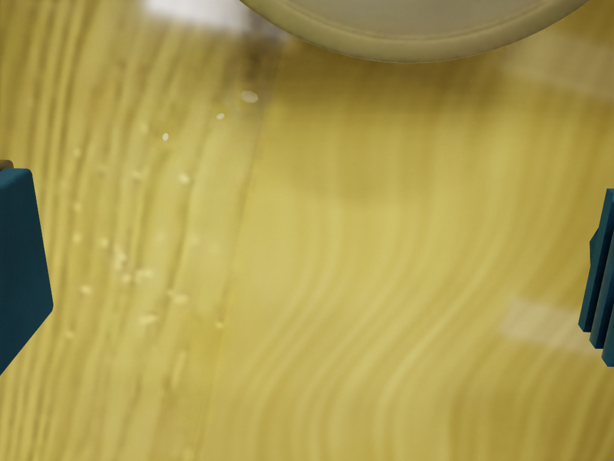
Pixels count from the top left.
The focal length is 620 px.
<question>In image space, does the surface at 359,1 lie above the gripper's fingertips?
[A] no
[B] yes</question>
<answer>B</answer>
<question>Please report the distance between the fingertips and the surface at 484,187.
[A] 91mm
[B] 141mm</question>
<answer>B</answer>
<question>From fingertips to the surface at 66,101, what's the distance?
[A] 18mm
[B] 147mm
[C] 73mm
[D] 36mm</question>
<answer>B</answer>
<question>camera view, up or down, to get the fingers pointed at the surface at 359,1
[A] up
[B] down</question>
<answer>A</answer>
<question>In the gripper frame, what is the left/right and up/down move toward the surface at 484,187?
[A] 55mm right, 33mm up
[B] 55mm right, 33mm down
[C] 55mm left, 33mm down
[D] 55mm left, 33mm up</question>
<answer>B</answer>
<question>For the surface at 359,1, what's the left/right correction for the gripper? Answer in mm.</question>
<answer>6mm right</answer>
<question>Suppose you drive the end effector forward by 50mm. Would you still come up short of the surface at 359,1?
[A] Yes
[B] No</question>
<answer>B</answer>
